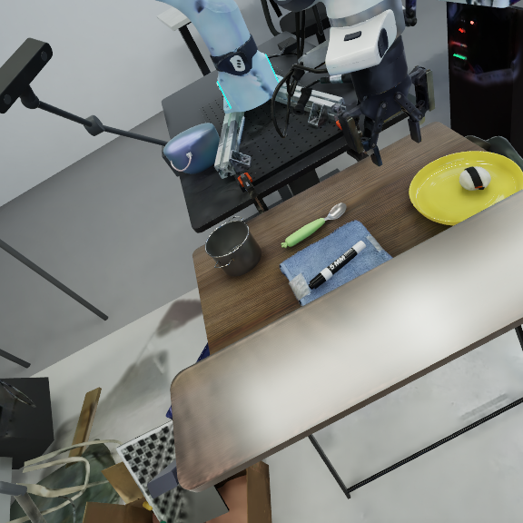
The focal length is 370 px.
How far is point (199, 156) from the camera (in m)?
0.947
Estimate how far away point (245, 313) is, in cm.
66.2
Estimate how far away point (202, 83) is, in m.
1.494
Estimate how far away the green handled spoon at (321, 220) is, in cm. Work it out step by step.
Actual size ~ 15.3 cm
Edge pixels: (282, 247), (345, 205)
Size in the image = sqrt((345 - 282)**2 + (247 - 205)**2) = 76 px
Distance from the camera = focal length * actual size / size in the image = 370 * 15.3 / 76 = 74.5 cm
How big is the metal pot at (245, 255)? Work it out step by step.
Actual size ~ 11.3 cm
Edge pixels: (219, 226), (246, 273)
Size in the image = sqrt((246 - 219)**2 + (273 - 226)**2) = 54 px
